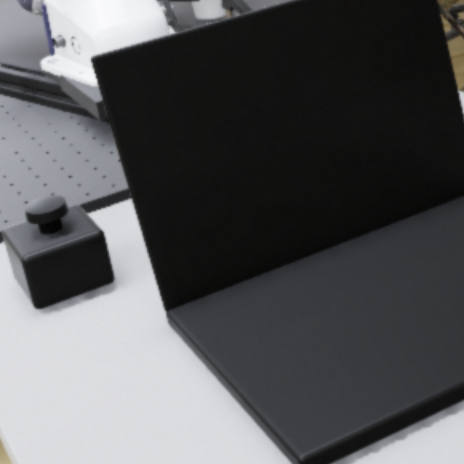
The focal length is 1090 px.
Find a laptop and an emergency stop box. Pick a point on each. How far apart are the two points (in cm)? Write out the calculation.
Laptop: at (389, 268), depth ≈ 96.3 cm
Emergency stop box: at (53, 250), depth ≈ 99.5 cm
Gap in the image plane ≈ 30.4 cm
Depth gap = 99.5 − 96.3 = 3.2 cm
Distance = √(gap in the image plane² + depth gap²) = √(30.4² + 3.2²) = 30.6 cm
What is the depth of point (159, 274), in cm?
94.1
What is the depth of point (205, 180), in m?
0.95
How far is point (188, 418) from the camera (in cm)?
83.2
